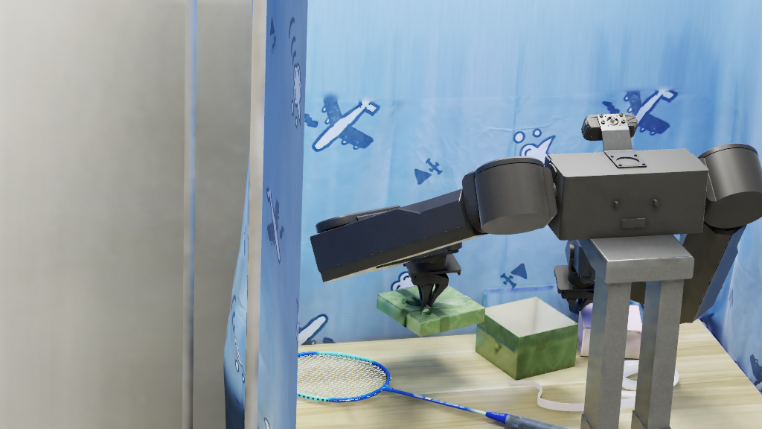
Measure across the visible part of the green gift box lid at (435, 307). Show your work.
True size ≈ 16.7 cm
Edges: (390, 316), (473, 300)
Apparent size = sqrt((473 - 390)^2 + (316 - 300)^2) = 85 px
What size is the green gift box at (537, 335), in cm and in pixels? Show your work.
True size ≈ 21.9 cm
Edges: (475, 349), (578, 327)
Apparent size = sqrt((578 - 475)^2 + (349 - 327)^2) = 105 px
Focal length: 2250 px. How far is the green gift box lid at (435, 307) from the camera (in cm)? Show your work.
Distance = focal length * true size / apparent size = 2250 * 16.7 / 85 = 442.1 cm
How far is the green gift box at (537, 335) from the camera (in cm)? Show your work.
Distance = focal length * true size / apparent size = 2250 * 21.9 / 105 = 469.3 cm
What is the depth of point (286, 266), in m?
3.835
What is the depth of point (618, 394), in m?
3.868
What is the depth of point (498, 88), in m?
4.472
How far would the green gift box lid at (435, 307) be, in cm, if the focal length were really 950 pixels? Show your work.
Distance = focal length * true size / apparent size = 950 * 16.7 / 85 = 186.6 cm
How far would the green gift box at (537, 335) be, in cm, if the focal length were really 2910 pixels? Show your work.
Distance = focal length * true size / apparent size = 2910 * 21.9 / 105 = 606.9 cm
